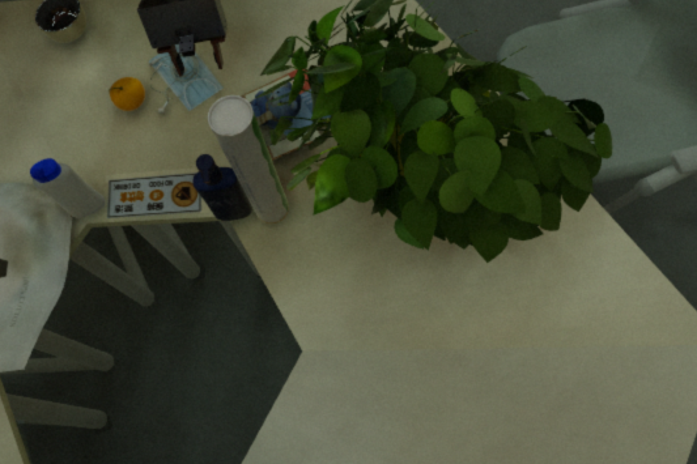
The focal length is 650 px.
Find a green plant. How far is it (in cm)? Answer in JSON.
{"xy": [430, 170], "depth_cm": 91.2}
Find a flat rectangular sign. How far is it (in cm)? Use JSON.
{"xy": [123, 194], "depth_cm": 137.3}
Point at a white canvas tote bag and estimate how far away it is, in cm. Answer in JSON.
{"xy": [20, 237], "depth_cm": 133.7}
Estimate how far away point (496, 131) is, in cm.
94.5
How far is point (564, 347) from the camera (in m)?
1.125
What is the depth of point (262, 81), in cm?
143.1
